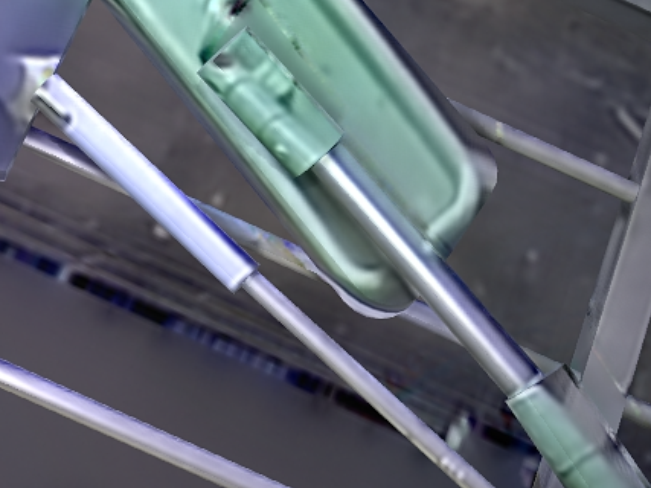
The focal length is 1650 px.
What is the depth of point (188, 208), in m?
0.783
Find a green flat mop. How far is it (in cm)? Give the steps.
Location: (378, 232)
Edge pixels: (302, 250), (463, 119)
Size in the image = sqrt((463 - 302)^2 + (250 - 119)^2) = 208 px
Physical size ≈ 10.9 cm
Depth = focal length * physical size / size in the image = 1650 * 10.9 / 208 = 86.5 cm
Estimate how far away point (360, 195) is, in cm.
79.3
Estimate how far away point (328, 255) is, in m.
0.794
